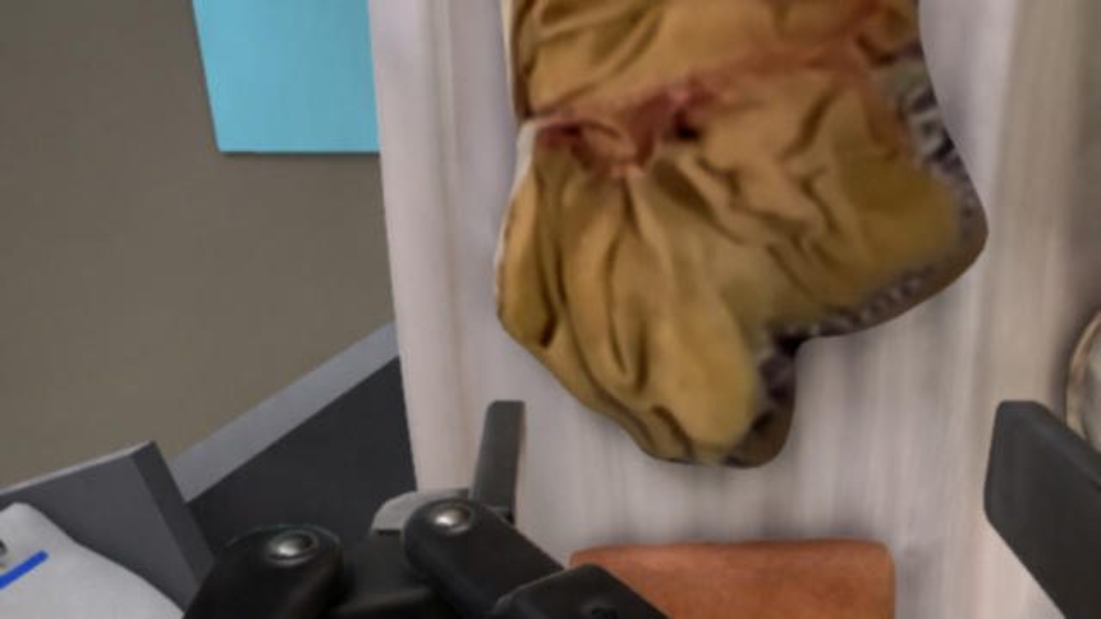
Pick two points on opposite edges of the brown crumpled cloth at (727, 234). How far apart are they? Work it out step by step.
Actual size ≈ 12.6 cm
Edge pixels: (498, 234), (987, 234)
Size in the image = 987 − 498 = 489 px
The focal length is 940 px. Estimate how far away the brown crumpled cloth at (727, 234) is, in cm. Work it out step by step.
Distance from the camera = focal length × actual size ÷ size in the image = 940 × 12.6 ÷ 489 = 24.2 cm
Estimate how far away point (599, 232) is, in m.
0.25
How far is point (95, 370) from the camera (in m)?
1.46
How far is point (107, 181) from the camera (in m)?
1.33
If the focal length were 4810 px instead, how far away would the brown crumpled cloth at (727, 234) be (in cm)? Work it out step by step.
Distance from the camera = focal length × actual size ÷ size in the image = 4810 × 12.6 ÷ 489 = 123.9 cm
